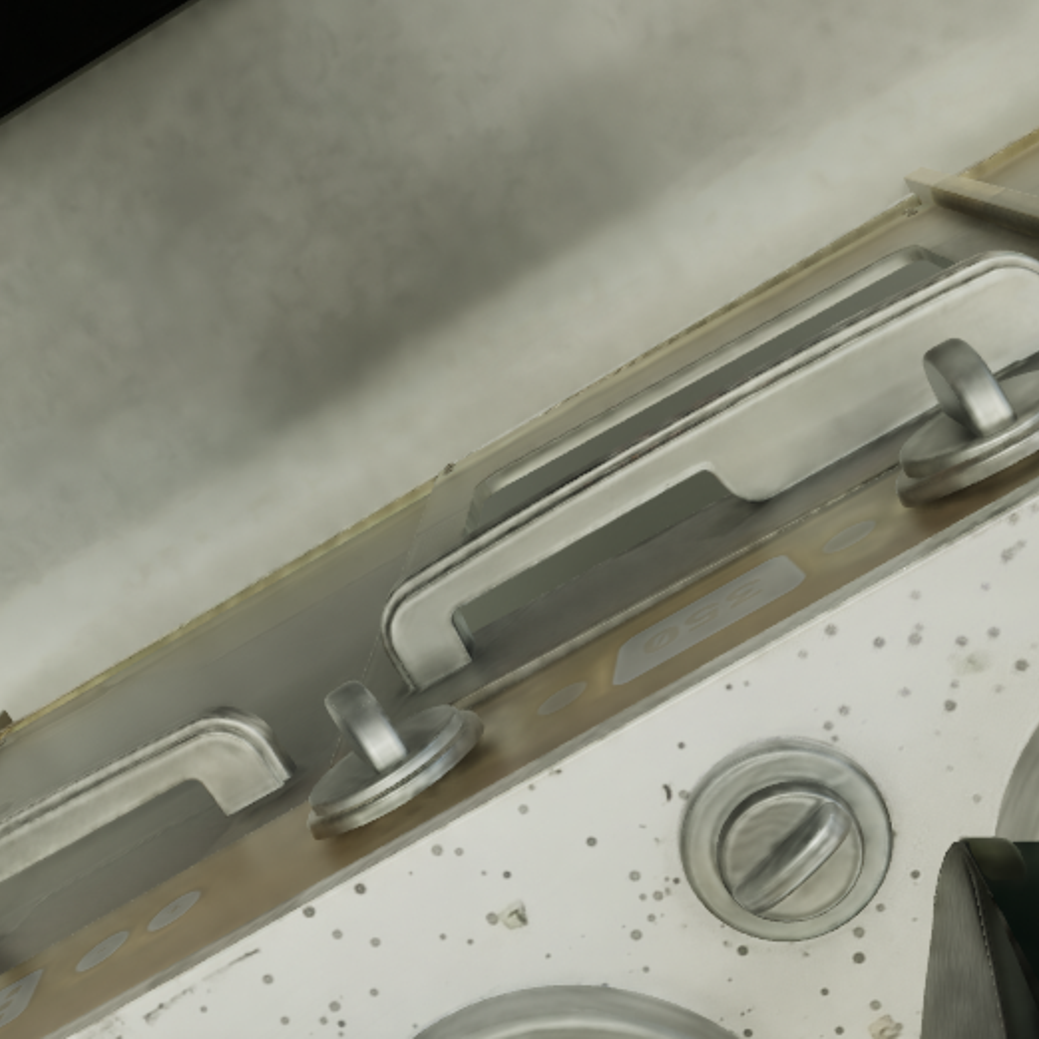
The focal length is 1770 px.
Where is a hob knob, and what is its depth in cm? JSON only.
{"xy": [789, 834], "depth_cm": 43.5}
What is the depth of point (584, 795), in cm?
44.8
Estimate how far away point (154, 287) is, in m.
0.996
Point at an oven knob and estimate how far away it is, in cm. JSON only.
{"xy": [405, 745], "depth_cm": 48.5}
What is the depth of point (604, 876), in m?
0.453
